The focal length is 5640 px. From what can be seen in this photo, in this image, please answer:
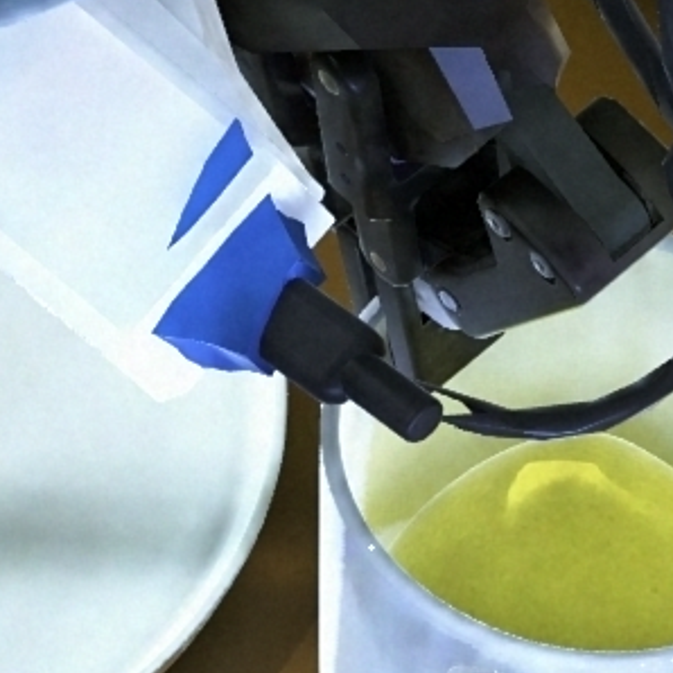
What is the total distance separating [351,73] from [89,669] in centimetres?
50.2

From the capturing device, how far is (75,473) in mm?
1401

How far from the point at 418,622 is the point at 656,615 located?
2.29 inches

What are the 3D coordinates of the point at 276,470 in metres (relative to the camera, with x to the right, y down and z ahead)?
(-0.015, 0.033, 1.387)

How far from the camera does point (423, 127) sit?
88.6cm

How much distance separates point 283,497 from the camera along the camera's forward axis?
55.68 inches

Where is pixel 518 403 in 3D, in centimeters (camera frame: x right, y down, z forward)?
(3.2, 1.2, 100.4)

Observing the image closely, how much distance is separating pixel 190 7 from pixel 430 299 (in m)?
0.168

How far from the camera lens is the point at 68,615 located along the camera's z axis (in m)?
1.373

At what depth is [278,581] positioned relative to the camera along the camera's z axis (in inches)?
54.98

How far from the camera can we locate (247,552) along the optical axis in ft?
4.495

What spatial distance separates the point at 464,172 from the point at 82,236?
170mm

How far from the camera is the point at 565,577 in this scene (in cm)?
96.8

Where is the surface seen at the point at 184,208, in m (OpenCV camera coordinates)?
(-0.021, -0.017, 0.771)

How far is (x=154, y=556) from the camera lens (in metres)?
1.386

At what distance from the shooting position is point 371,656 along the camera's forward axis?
3.119 feet

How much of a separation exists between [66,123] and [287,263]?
0.038m
